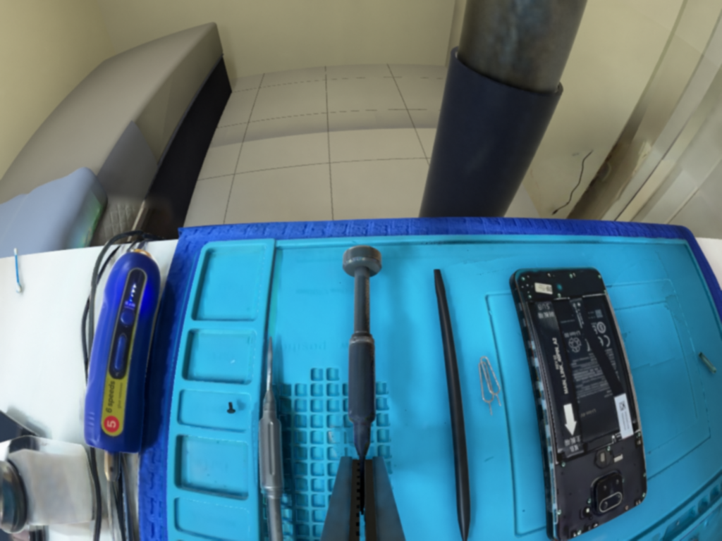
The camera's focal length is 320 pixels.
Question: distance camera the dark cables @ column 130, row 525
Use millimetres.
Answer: 102 mm

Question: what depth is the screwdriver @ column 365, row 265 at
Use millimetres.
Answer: 154 mm

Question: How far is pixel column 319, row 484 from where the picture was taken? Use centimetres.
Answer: 12.6 cm

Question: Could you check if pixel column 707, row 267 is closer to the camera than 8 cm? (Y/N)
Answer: N

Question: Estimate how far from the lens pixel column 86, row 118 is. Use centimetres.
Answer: 82.5 cm

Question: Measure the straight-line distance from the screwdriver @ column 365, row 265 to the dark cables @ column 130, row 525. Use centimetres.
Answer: 20.1 cm

